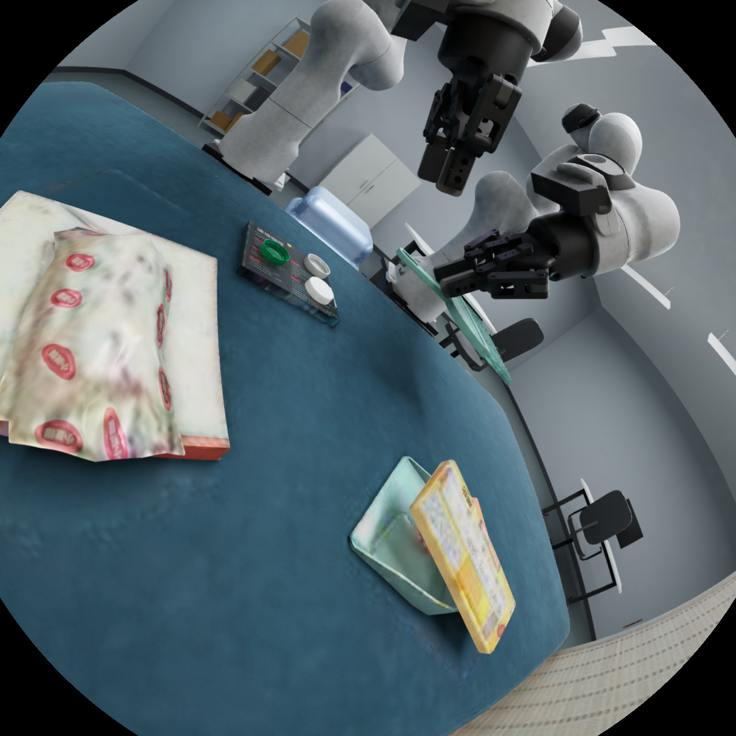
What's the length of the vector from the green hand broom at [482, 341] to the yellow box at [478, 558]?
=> about 21.3 cm
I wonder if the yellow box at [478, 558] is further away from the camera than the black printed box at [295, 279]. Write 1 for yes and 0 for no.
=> 0
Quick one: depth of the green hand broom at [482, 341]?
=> about 30.1 cm
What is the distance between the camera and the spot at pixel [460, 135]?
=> about 16.8 cm
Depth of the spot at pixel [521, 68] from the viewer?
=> about 12.7 cm
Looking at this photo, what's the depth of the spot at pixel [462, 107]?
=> about 16.4 cm
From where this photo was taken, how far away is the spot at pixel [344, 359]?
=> about 34.3 cm
